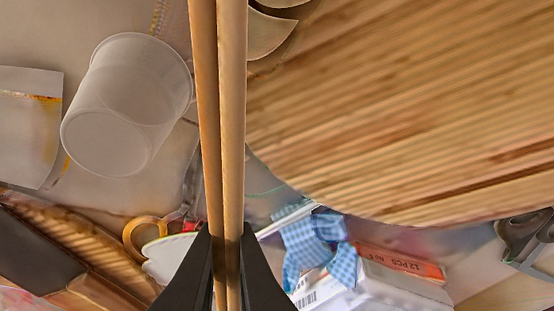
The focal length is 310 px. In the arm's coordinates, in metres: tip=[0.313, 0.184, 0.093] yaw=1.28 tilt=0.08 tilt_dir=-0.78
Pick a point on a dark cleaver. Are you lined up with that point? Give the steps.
Dark cleaver: pixel (28, 266)
Going straight down, the gripper lands at: (236, 85)
Offset right in the picture ≈ -0.228 m
Offset up in the picture ≈ -0.217 m
Picture right, in the arm's axes = (cos(yaw), sin(yaw)) = (cos(1.28), sin(1.28)) = (0.287, 0.958)
Picture up, in the arm's axes = (-sin(yaw), cos(yaw)) = (-0.958, 0.287)
Move = offset right · picture right + offset up · picture up = -0.228 · (0.287, 0.958) + (-0.217) · (-0.958, 0.287) = (0.142, -0.281) m
Goal = tip + move = (0.313, 0.184) + (0.142, -0.281) = (0.455, -0.097) m
Distance to move = √(0.142² + (-0.281)²) = 0.315 m
Lined up (within 0.02 m)? 0.315 ≥ 0.02, so no
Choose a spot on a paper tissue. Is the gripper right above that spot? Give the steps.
Paper tissue: pixel (20, 120)
Going straight down, the gripper lands at: (236, 85)
Offset right in the picture ≈ -0.153 m
Offset up in the picture ≈ -0.026 m
Picture right, in the arm's axes = (cos(yaw), sin(yaw)) = (cos(1.28), sin(1.28)) = (0.287, 0.958)
Picture up, in the arm's axes = (-sin(yaw), cos(yaw)) = (-0.958, 0.287)
Move = offset right · picture right + offset up · picture up = -0.153 · (0.287, 0.958) + (-0.026) · (-0.958, 0.287) = (-0.019, -0.154) m
Goal = tip + move = (0.313, 0.184) + (-0.019, -0.154) = (0.294, 0.030) m
Distance to move = √((-0.019)² + (-0.154)²) = 0.155 m
Lined up (within 0.02 m)? 0.155 ≥ 0.02, so no
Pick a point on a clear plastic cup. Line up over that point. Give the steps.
Clear plastic cup: pixel (120, 104)
Going straight down, the gripper lands at: (236, 85)
Offset right in the picture ≈ -0.058 m
Offset up in the picture ≈ 0.015 m (measured in the arm's xy plane; from this camera angle, the point appears below the landing spot)
Picture right, in the arm's axes = (cos(yaw), sin(yaw)) = (cos(1.28), sin(1.28)) = (0.287, 0.958)
Picture up, in the arm's axes = (-sin(yaw), cos(yaw)) = (-0.958, 0.287)
Move = offset right · picture right + offset up · picture up = -0.058 · (0.287, 0.958) + 0.015 · (-0.958, 0.287) = (-0.031, -0.051) m
Goal = tip + move = (0.313, 0.184) + (-0.031, -0.051) = (0.282, 0.133) m
Distance to move = √((-0.031)² + (-0.051)²) = 0.060 m
Lined up before the move (within 0.02 m)? 0.060 ≥ 0.02, so no
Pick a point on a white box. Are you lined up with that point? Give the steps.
White box: pixel (408, 281)
Going straight down, the gripper lands at: (236, 85)
Offset right in the picture ≈ 0.181 m
Offset up in the picture ≈ -0.213 m
Picture right, in the arm's axes = (cos(yaw), sin(yaw)) = (cos(1.28), sin(1.28)) = (0.287, 0.958)
Picture up, in the arm's axes = (-sin(yaw), cos(yaw)) = (-0.958, 0.287)
Move = offset right · picture right + offset up · picture up = 0.181 · (0.287, 0.958) + (-0.213) · (-0.958, 0.287) = (0.256, 0.112) m
Goal = tip + move = (0.313, 0.184) + (0.256, 0.112) = (0.569, 0.296) m
Distance to move = √(0.256² + 0.112²) = 0.279 m
Lined up (within 0.02 m)? 0.279 ≥ 0.02, so no
